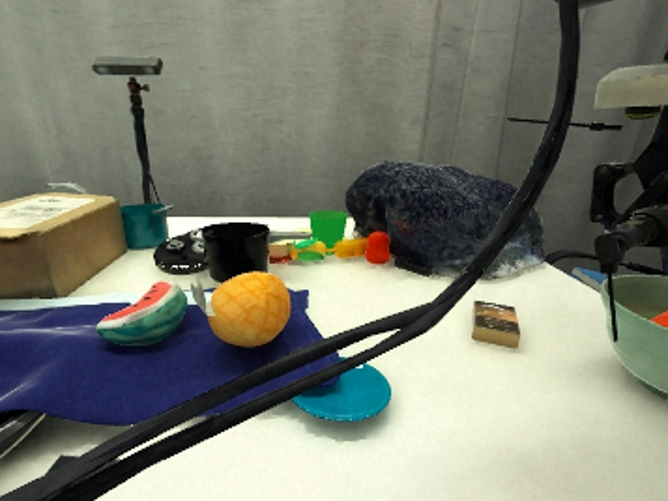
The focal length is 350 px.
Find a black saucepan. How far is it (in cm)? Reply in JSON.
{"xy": [246, 253], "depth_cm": 54.9}
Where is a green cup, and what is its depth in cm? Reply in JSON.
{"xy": [332, 227], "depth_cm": 67.5}
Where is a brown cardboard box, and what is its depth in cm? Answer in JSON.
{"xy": [4, 249], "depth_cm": 48.3}
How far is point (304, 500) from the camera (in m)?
0.241
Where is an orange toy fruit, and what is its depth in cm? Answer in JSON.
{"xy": [264, 309], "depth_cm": 35.4}
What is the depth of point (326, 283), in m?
0.582
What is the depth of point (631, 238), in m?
0.157
